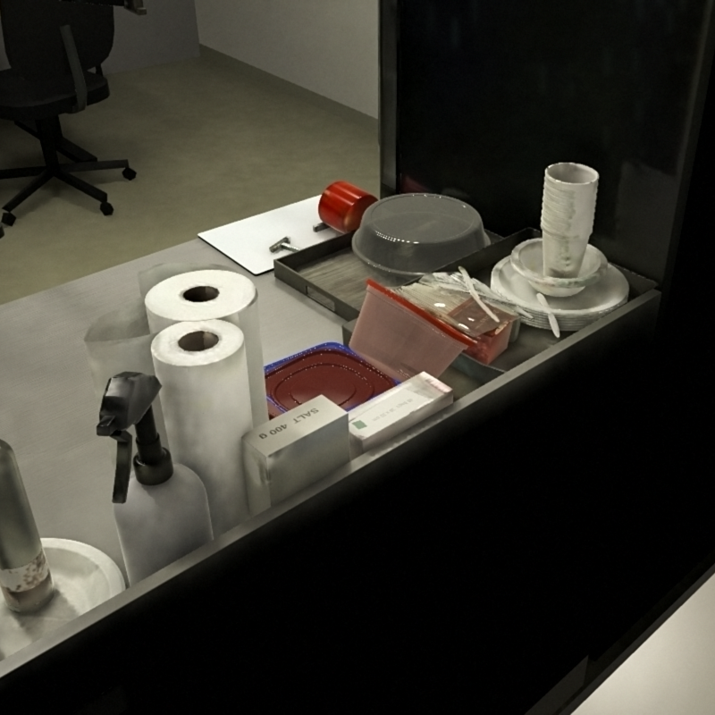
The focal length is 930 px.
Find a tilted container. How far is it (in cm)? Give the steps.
Position in the image: (403, 357)
Opposite edges: (358, 317), (444, 370)
Span in pixels = √((444 − 358)² + (370 − 317)²) = 101 px
Real span ≈ 14.2 cm
Distance from the camera = focal length × real span ÷ span in pixels = 930 × 14.2 ÷ 101 = 130.8 cm
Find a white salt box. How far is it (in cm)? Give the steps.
Position in the image: (267, 450)
Opposite edges: (245, 476), (348, 418)
Span in pixels = √((348 − 245)² + (476 − 418)²) = 118 px
Real span ≈ 13.2 cm
Distance from the camera = focal length × real span ÷ span in pixels = 930 × 13.2 ÷ 118 = 104.0 cm
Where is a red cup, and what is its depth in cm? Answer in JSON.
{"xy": [343, 206], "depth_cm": 174.4}
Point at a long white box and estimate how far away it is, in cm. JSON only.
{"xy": [386, 417], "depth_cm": 115.8}
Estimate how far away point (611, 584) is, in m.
1.972
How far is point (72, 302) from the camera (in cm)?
155.1
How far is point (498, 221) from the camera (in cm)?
176.9
